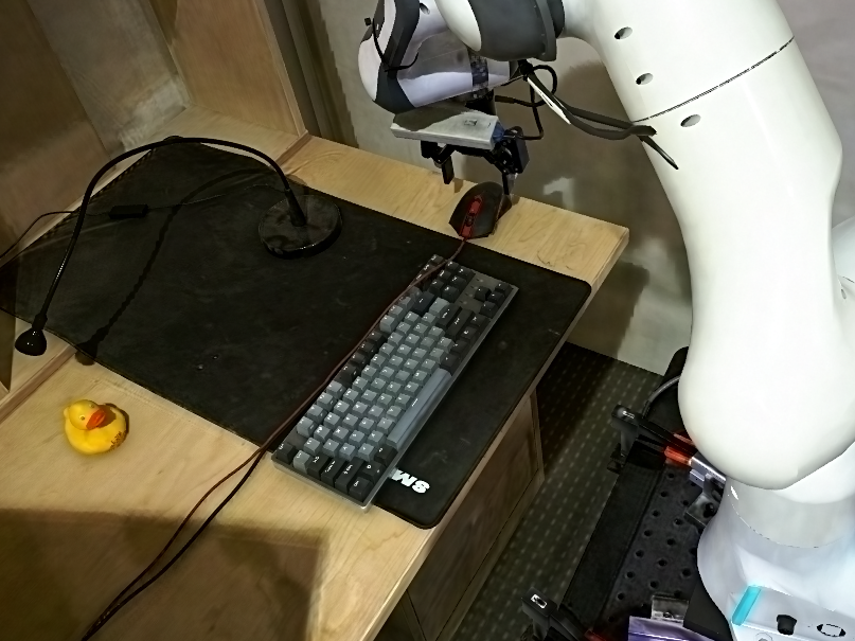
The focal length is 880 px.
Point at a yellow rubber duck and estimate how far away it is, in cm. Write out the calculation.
Pixel: (100, 437)
Edge pixels: (64, 426), (125, 426)
Span in the image = 125 − 64 = 61 px
Real span ≈ 7.3 cm
Depth = focal length × real span ÷ span in the image = 880 × 7.3 ÷ 61 = 105.3 cm
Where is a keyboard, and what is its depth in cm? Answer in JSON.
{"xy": [408, 359], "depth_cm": 106.5}
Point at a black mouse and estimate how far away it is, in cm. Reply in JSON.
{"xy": [487, 209], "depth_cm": 124.8}
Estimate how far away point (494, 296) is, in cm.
112.8
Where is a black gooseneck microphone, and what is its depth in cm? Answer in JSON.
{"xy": [286, 234], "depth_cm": 126.1}
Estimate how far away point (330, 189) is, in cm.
136.4
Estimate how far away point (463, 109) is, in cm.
107.4
